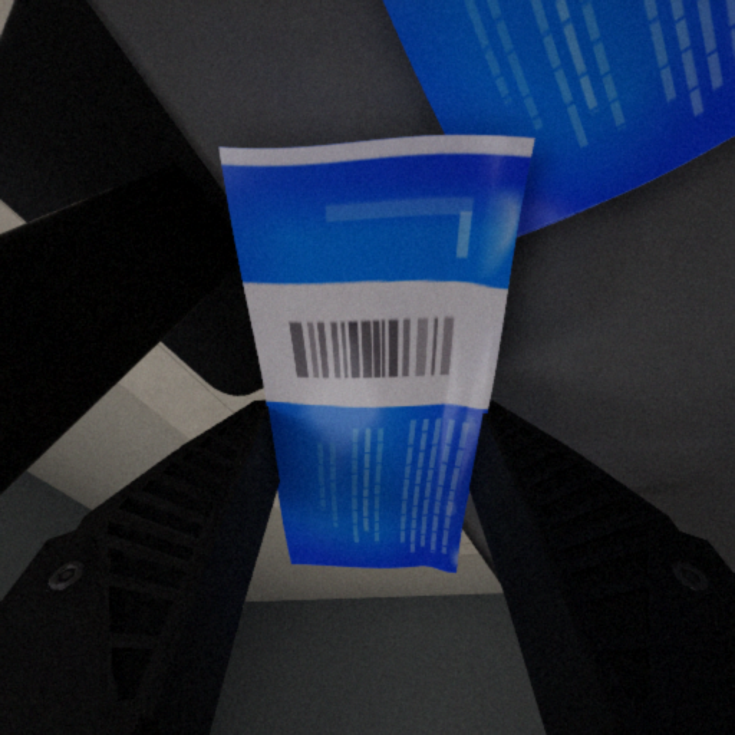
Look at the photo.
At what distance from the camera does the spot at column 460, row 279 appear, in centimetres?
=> Around 8.1 centimetres.
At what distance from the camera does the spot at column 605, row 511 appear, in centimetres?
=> Around 7.2 centimetres.
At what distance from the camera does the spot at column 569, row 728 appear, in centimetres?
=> Around 5.5 centimetres.
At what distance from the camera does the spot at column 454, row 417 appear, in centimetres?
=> Around 9.9 centimetres.
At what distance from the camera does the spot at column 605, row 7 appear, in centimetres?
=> Around 6.6 centimetres.
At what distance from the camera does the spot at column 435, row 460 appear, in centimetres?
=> Around 10.7 centimetres.
